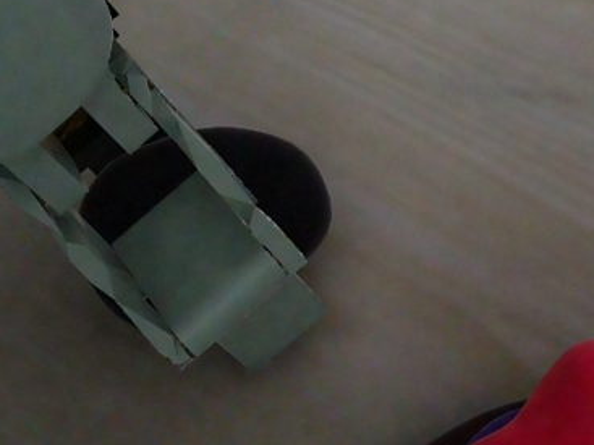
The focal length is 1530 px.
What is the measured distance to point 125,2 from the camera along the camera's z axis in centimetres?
45.8

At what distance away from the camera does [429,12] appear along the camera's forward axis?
1.499 feet

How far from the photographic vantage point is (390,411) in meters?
0.347

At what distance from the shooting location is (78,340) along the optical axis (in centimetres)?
36.0

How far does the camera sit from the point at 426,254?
384 millimetres

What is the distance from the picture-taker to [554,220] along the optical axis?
39.4 cm

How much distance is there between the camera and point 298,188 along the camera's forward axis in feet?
1.190

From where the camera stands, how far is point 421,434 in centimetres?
34.3

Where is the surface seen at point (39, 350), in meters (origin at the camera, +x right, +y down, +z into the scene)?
(-0.061, 0.030, 0.358)

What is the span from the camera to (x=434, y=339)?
0.364 meters
